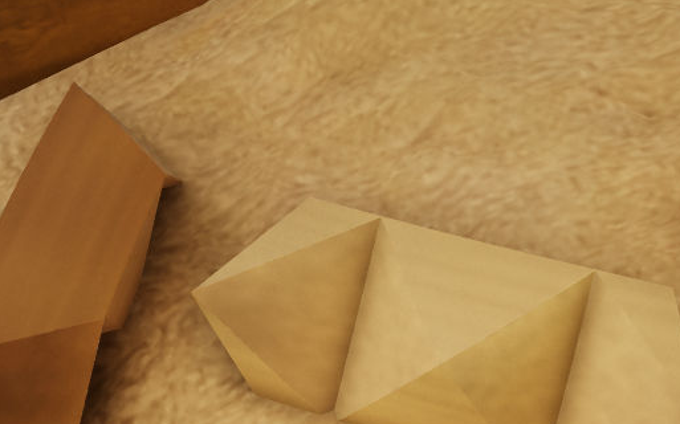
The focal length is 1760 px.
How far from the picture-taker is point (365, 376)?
0.26 m

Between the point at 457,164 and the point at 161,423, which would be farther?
the point at 457,164

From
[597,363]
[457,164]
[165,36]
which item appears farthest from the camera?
[165,36]

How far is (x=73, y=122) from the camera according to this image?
0.29 meters

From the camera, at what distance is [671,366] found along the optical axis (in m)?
0.25

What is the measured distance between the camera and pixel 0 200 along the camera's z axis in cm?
29.4

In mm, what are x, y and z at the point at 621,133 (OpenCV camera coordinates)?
(49, -14, 306)

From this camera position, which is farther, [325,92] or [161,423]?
[325,92]

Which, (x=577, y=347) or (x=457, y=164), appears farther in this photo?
(x=457, y=164)

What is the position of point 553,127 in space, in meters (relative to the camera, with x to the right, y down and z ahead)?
(0.037, -0.014, 0.304)

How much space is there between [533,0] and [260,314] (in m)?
0.10

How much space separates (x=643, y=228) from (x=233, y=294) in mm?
73

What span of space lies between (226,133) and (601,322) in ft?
0.27

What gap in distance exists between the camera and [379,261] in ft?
0.87

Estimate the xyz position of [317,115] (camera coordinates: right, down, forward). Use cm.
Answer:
(-0.4, -1.7, 30.8)

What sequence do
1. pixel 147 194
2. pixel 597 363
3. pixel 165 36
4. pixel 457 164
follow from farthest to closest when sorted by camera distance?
pixel 165 36, pixel 457 164, pixel 147 194, pixel 597 363

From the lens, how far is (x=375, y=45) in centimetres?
31.8

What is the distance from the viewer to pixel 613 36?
0.32 metres

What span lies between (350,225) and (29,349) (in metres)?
0.05

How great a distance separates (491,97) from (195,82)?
5.2 cm

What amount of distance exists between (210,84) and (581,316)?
8.7cm

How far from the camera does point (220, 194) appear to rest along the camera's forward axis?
29.6cm

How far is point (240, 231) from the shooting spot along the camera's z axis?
0.958 feet
